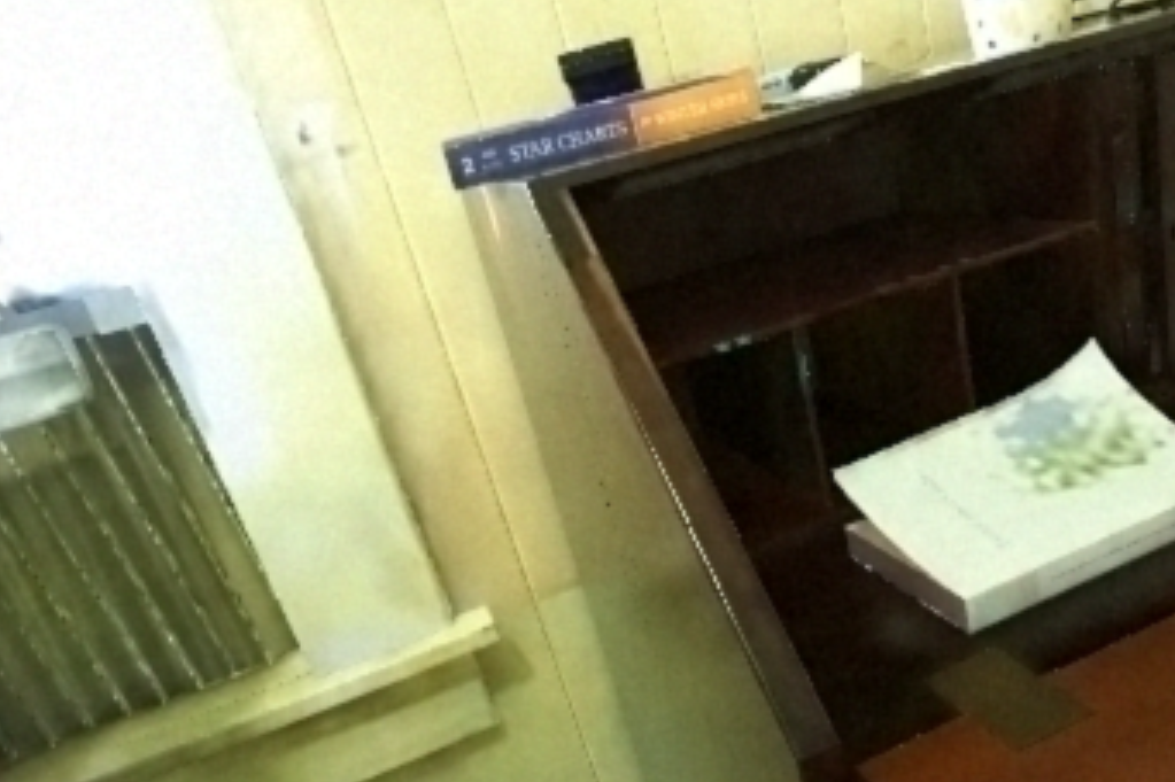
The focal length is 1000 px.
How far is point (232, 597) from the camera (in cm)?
87.8
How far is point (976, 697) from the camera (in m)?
0.461
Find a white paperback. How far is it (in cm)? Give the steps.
Pixel: (963, 494)
Endpoints: (865, 565), (1171, 422)
Size in the image = √((1171 − 865)² + (565 − 422)²) = 338 px
Real size ≈ 20.4 cm
Distance = focal length × real size ÷ size in the image = 1000 × 20.4 ÷ 338 = 60.4 cm
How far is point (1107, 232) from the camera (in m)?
0.699
